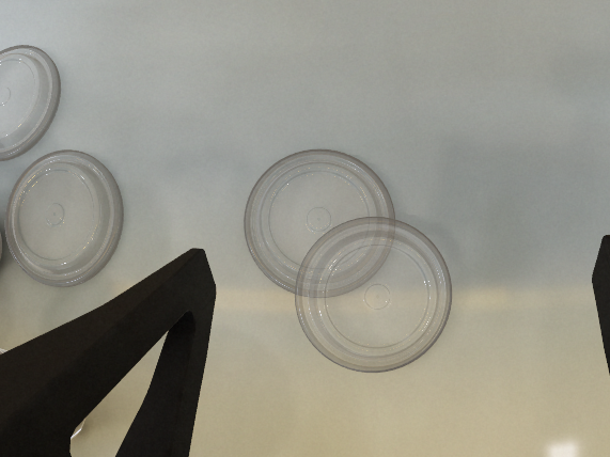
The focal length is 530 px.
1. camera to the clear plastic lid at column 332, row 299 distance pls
30.1 centimeters
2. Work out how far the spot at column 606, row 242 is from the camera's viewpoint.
10.0 centimeters
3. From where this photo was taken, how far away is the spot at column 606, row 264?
10.0 centimeters
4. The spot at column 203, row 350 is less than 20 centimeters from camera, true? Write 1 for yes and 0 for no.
1
